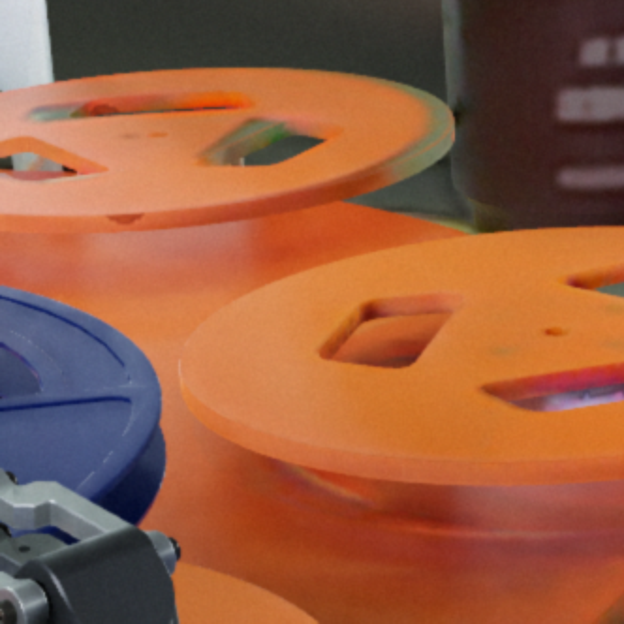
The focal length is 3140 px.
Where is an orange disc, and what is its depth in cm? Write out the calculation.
Position in the image: (149, 153)
Opposite edges: (43, 157), (454, 132)
Span in the image = √((454 - 43)² + (157 - 132)²) = 412 px
Real span ≈ 19.4 cm
Distance from the camera = focal length × real span / span in the image = 3140 × 19.4 / 412 = 147.9 cm
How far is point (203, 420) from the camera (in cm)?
110.8
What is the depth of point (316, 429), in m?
1.07
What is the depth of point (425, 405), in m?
1.09
